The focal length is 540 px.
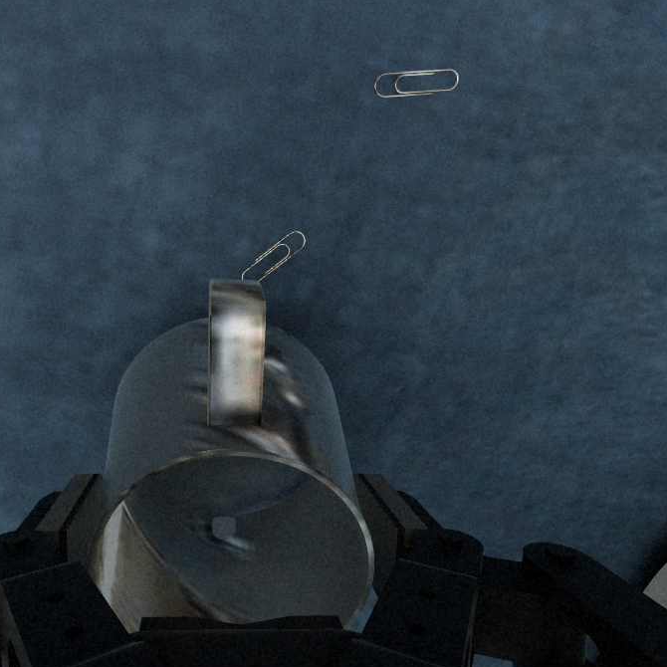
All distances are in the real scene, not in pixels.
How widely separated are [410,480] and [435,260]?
9.7cm

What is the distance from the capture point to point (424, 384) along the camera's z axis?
0.23 m

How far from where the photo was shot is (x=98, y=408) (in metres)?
0.20

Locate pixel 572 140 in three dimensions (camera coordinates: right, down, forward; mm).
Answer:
(79, -67, 213)

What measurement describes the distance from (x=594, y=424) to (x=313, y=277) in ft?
0.46

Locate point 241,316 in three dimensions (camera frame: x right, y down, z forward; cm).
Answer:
(-2.0, -0.3, 11.0)

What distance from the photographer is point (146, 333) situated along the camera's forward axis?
0.653ft

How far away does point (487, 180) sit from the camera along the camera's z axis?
0.690ft

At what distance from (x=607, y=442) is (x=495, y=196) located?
12.2 centimetres

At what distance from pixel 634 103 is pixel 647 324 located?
3.30 inches

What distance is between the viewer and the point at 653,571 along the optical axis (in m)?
0.29

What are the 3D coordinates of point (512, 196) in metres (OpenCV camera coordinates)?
(0.061, -0.049, 0.214)

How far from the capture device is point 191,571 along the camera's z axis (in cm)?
15.5

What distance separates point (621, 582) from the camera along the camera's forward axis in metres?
0.10

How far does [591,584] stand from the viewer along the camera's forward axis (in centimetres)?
9.9

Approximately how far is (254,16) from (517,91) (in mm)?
92

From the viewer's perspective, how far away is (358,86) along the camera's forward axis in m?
0.19

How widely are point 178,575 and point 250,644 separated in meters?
0.09
